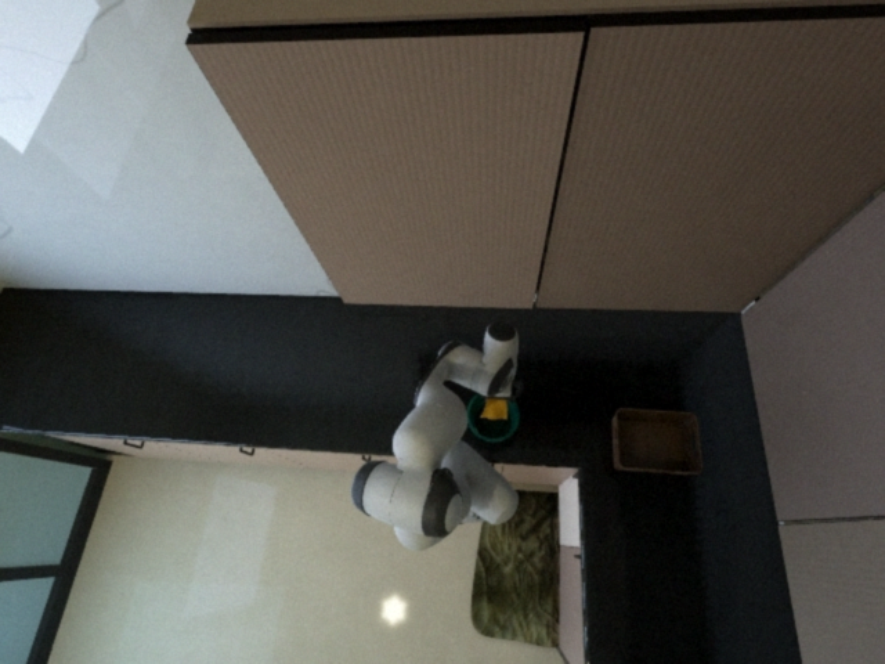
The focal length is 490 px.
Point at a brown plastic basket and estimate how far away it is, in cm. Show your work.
Position in the image: (645, 430)
Endpoints: (655, 472), (659, 411)
Span in pixels = sqrt((659 - 655)**2 + (472 - 411)**2) = 61 px
Actual span ~ 19.3 cm
Depth = focal length * actual span / span in pixels = 490 * 19.3 / 61 = 155.0 cm
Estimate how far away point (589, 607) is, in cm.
138.4
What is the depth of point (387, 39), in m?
0.535
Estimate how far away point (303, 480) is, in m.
2.440
